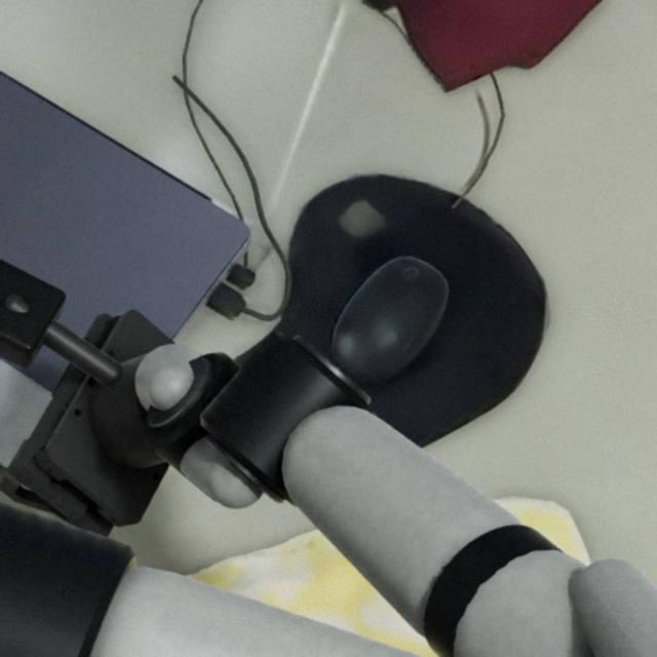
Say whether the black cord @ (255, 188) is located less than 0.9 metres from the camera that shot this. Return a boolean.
False
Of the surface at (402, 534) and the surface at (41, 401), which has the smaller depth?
The surface at (402, 534)
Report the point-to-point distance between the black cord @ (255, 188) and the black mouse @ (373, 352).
0.15 metres
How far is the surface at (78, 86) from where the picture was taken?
1.33 metres
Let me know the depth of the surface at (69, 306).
1.23 metres
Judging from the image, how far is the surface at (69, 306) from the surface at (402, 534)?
0.51 metres
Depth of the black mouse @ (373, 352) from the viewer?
1.21 metres
